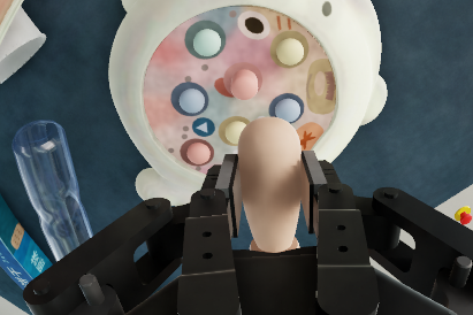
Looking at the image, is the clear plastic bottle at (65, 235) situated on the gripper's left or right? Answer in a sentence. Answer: To grasp the clear plastic bottle at (65, 235), the jaws have to slide left.
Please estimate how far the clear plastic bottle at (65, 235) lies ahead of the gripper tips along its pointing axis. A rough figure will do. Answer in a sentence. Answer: Along the tool axis, the clear plastic bottle at (65, 235) sits beyond the tool tip by 4 in.
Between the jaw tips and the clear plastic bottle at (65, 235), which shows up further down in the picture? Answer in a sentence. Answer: The clear plastic bottle at (65, 235) is further down in the picture.
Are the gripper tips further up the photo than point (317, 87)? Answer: No.
